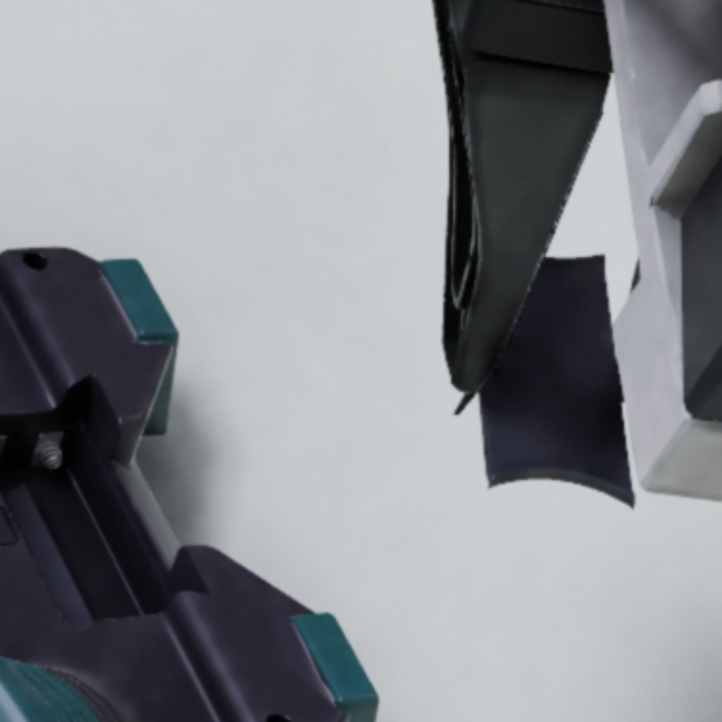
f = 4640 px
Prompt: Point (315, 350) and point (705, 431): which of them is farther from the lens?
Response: point (315, 350)

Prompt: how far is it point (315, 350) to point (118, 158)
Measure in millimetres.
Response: about 60 mm

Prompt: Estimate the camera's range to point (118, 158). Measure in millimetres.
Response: about 852 mm

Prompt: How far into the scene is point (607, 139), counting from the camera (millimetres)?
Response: about 857 mm

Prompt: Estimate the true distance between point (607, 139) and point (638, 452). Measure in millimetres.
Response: about 281 mm

